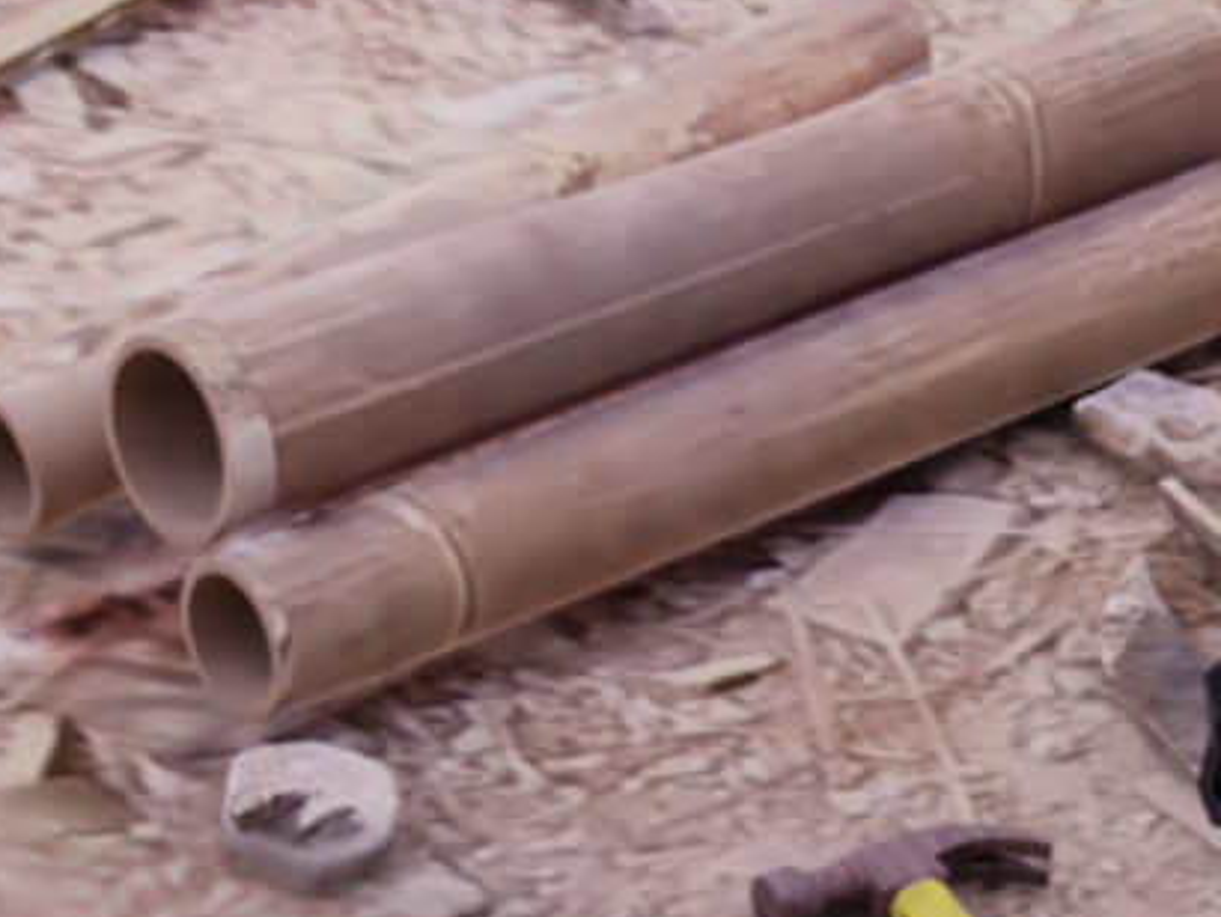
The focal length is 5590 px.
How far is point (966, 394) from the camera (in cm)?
224.7
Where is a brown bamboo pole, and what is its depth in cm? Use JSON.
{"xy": [460, 370], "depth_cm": 211.9}
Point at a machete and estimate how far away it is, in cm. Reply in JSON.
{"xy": [1145, 668], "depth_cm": 215.3}
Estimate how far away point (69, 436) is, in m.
2.18
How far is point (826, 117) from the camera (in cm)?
227.1
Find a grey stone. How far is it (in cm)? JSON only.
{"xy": [311, 835], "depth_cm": 204.5}
